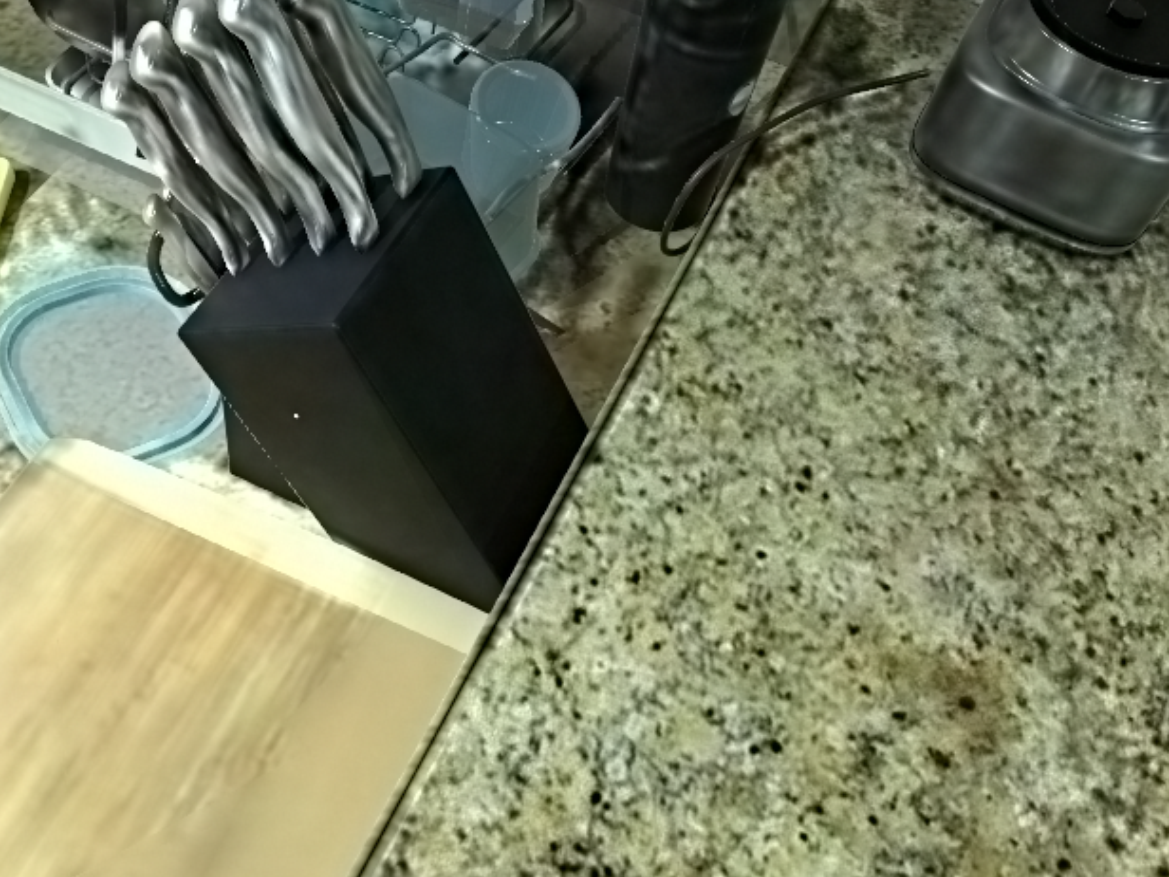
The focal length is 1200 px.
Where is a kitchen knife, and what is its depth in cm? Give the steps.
Location: (162, 133)
Edge pixels: (106, 72), (246, 263)
Apparent size = √((246 − 106)² + (263 − 72)²) = 237 px
Physical size ≈ 11.4 cm
Depth = focal length × physical size / apparent size = 1200 × 11.4 / 237 = 57.7 cm
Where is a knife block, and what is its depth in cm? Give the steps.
Location: (395, 357)
Edge pixels: (202, 368), (483, 224)
Apparent size = √((483 − 202)² + (368 − 224)²) = 316 px
Physical size ≈ 16.8 cm
Depth = focal length × physical size / apparent size = 1200 × 16.8 / 316 = 63.8 cm
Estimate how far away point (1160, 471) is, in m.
0.704
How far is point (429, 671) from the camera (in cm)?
69.1
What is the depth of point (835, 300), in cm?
74.6
